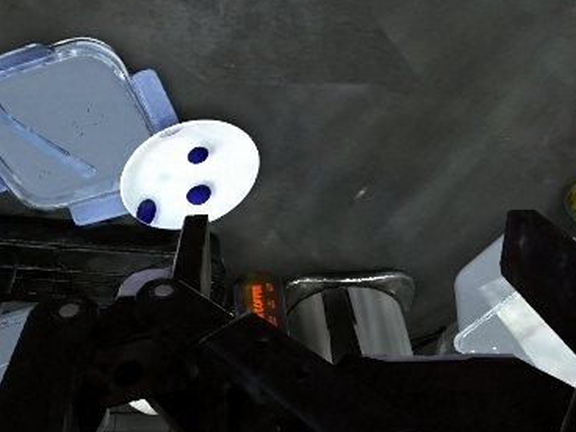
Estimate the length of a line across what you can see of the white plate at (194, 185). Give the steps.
Real span: about 13.9 cm
Opposite edges: (120, 188), (259, 158)
Apparent span = sqrt((259 - 120)^2 + (188 - 158)^2) = 142 px
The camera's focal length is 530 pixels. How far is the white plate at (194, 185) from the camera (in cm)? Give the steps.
Distance from the camera = focal length * real span / apparent span = 530 * 13.9 / 142 = 51.9 cm
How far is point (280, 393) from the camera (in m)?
0.08
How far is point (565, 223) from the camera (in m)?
0.62
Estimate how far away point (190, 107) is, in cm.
51.1
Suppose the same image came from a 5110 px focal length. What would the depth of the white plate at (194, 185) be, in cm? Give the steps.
Distance from the camera = focal length * real span / apparent span = 5110 * 13.9 / 142 = 500.2 cm
